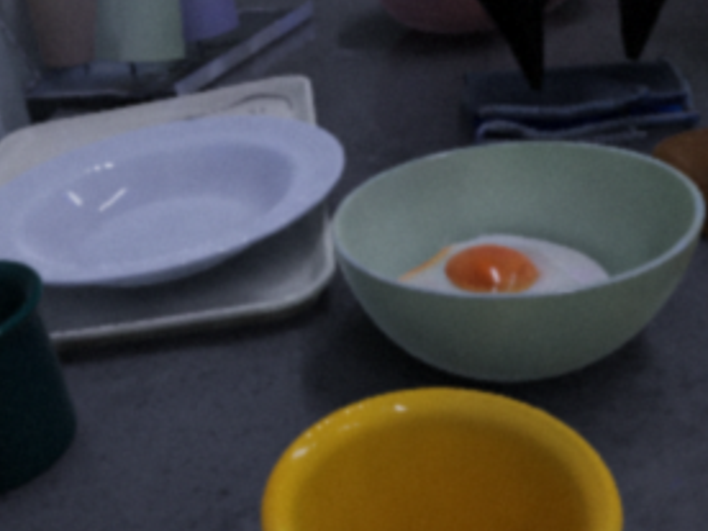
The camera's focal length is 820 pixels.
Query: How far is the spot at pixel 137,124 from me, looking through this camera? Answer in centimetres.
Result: Somewhere near 70.2 cm.
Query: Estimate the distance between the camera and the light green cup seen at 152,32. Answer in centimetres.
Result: Approximately 73.3 cm.
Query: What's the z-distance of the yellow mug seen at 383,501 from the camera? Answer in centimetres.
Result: 23.1 cm from the camera.
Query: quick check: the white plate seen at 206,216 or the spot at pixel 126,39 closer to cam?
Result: The white plate seen at 206,216 is nearer.
